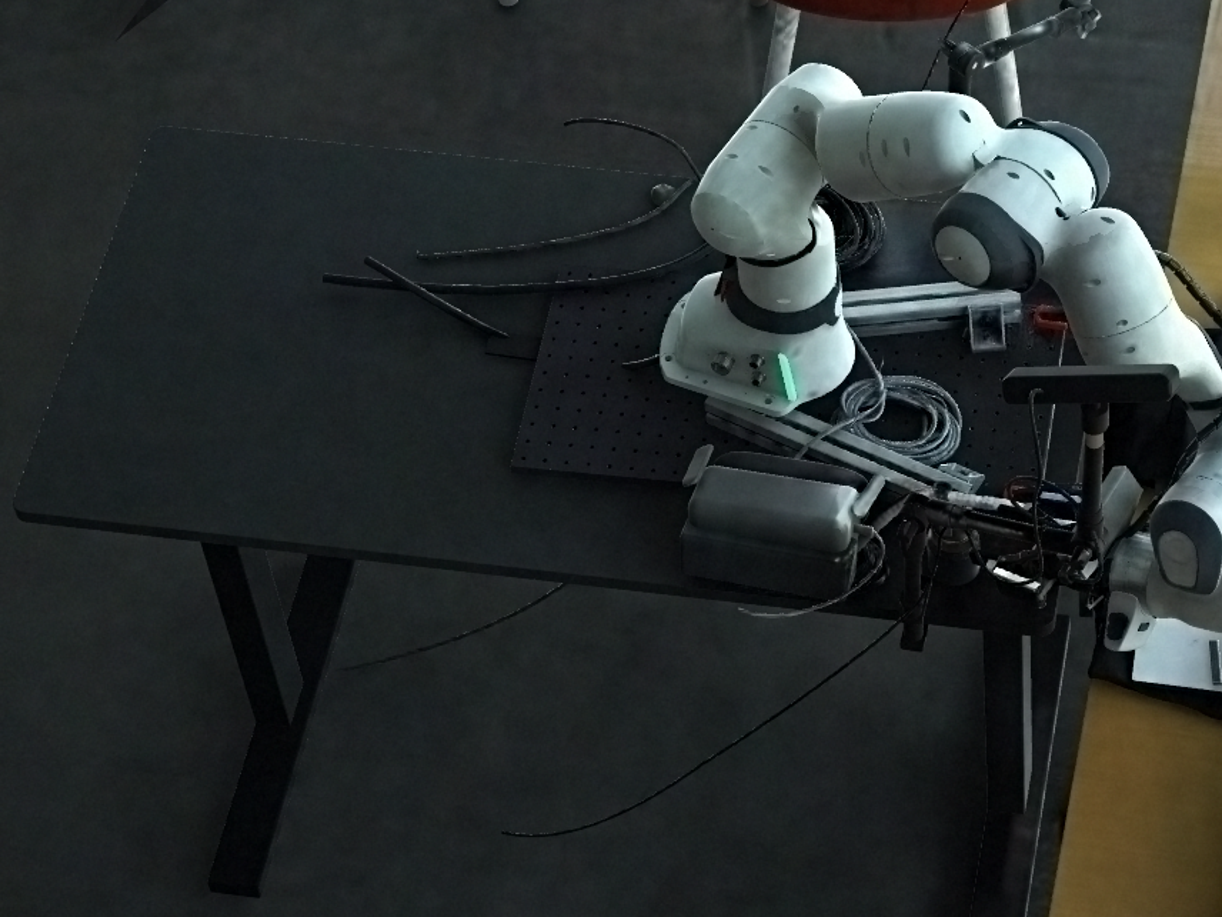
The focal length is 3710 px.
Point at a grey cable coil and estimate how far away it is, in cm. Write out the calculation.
Position in the image: (848, 404)
Edges: (841, 398), (959, 443)
Apparent size = sqrt((959 - 841)**2 + (443 - 398)**2) = 126 px
Real size ~ 14.7 cm
Distance from the camera = focal length * real size / apparent size = 3710 * 14.7 / 126 = 432.8 cm
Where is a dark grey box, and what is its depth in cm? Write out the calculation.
Position in the image: (760, 509)
Edges: (829, 604), (851, 470)
Apparent size = sqrt((851 - 829)**2 + (604 - 470)**2) = 136 px
Real size ~ 16.0 cm
Distance from the camera = focal length * real size / apparent size = 3710 * 16.0 / 136 = 436.5 cm
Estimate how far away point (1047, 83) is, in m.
5.787
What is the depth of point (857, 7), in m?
5.305
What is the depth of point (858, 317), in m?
4.342
